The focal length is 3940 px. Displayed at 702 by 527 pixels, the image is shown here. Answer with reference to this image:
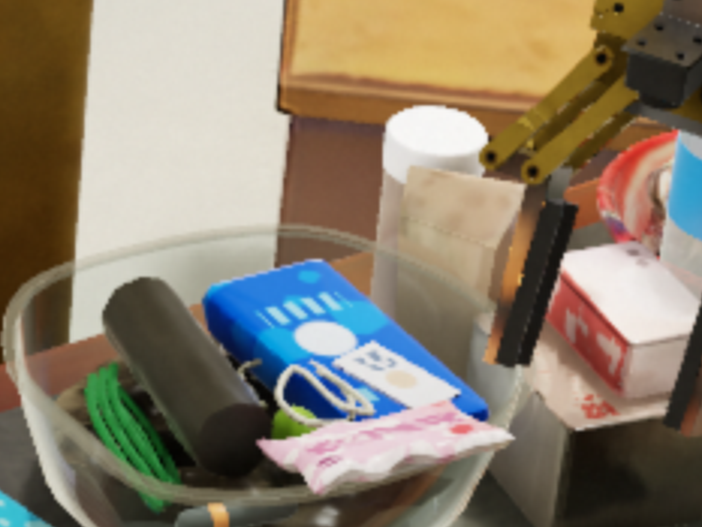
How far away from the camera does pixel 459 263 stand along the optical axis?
1846 millimetres

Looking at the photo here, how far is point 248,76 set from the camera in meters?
3.29

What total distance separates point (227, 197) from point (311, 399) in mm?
1361

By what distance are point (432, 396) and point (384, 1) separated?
1021 millimetres

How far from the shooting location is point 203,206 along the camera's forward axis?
10.187 ft

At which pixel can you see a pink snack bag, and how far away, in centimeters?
(441,441), 169.5 centimeters

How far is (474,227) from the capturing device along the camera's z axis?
1.84 metres

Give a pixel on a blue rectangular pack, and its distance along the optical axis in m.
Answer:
(272, 305), 1.820 m

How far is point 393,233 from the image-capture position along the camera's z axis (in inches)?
74.21

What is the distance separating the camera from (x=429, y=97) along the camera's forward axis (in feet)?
8.67

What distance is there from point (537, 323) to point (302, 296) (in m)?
0.30

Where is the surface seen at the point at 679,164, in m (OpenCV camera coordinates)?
(0.151, -0.046, 1.817)

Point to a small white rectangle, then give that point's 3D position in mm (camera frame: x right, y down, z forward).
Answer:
[396, 371], at (20, 49, 1777)

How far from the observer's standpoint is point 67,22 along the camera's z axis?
195.4 centimetres

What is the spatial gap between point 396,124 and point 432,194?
0.149 ft

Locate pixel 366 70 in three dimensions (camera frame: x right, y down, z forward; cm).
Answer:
(1.0, -13.1, 266.6)

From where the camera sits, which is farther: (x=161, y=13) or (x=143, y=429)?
(x=161, y=13)

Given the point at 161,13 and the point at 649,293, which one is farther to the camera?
the point at 161,13

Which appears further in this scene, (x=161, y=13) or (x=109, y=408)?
(x=161, y=13)

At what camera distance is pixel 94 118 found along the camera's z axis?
3208 millimetres
